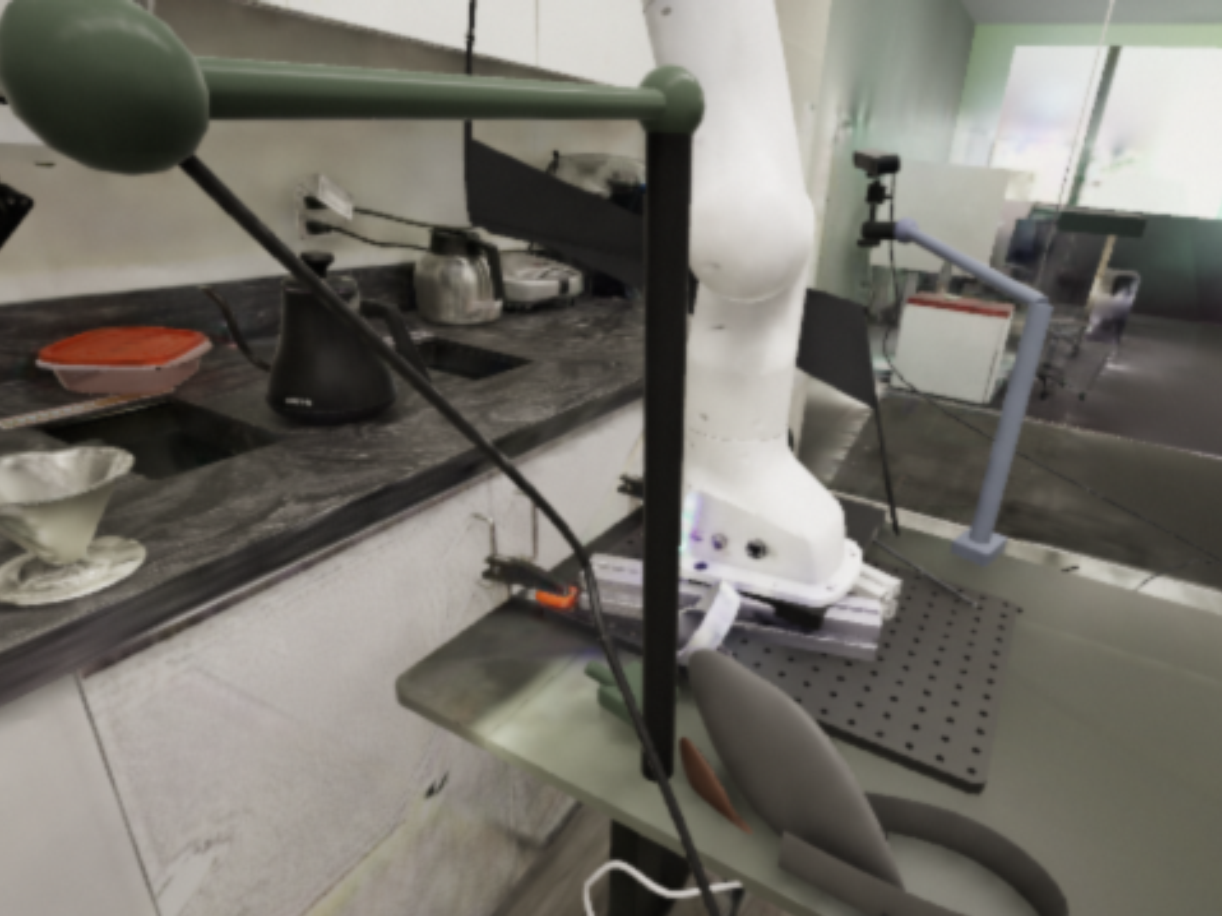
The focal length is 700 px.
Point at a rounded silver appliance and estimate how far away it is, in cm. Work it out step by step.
Location: (470, 279)
Edges: (459, 234), (459, 325)
Apparent size = 325 − 234 = 91 px
Real size ≈ 16.9 cm
Distance from the camera = focal length × real size ÷ apparent size = 700 × 16.9 ÷ 91 = 130.0 cm
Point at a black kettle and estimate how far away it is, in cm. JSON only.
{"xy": [358, 391], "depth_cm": 85.2}
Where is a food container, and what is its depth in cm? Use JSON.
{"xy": [174, 371], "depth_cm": 91.8}
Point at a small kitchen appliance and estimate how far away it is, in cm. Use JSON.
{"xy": [554, 292], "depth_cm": 149.0}
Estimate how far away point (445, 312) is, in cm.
133.1
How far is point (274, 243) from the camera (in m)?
0.201
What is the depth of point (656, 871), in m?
1.084
